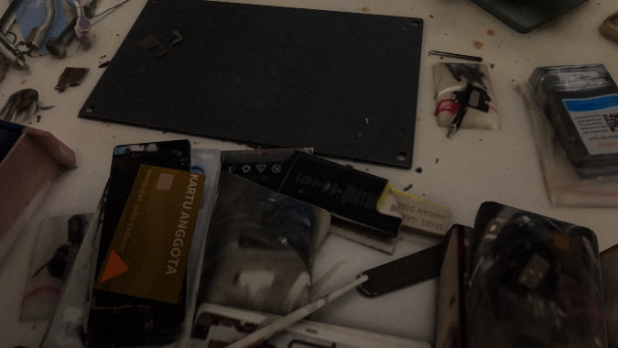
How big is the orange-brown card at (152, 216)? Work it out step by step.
True span ~ 9.2 cm
Edge pixels: (135, 296), (163, 167)
Span in the image = sqrt((163 - 135)**2 + (296 - 167)**2) = 132 px
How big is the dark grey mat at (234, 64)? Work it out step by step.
True span ~ 32.1 cm
Edge pixels: (119, 46), (417, 93)
Span in the image = sqrt((417 - 119)**2 + (93 - 46)**2) = 302 px
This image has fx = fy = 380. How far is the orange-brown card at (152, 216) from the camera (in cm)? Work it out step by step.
Depth = focal length * true span / span in the image = 380 * 9.2 / 132 = 26.5 cm
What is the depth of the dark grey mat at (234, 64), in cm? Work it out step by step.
Depth = focal length * true span / span in the image = 380 * 32.1 / 302 = 40.4 cm
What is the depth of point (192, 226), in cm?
25.8
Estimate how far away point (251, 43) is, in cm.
41.6
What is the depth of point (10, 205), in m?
0.31
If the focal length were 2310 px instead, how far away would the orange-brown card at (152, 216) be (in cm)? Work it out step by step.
Depth = focal length * true span / span in the image = 2310 * 9.2 / 132 = 161.0 cm
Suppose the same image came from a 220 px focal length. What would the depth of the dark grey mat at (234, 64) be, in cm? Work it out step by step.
Depth = focal length * true span / span in the image = 220 * 32.1 / 302 = 23.4 cm
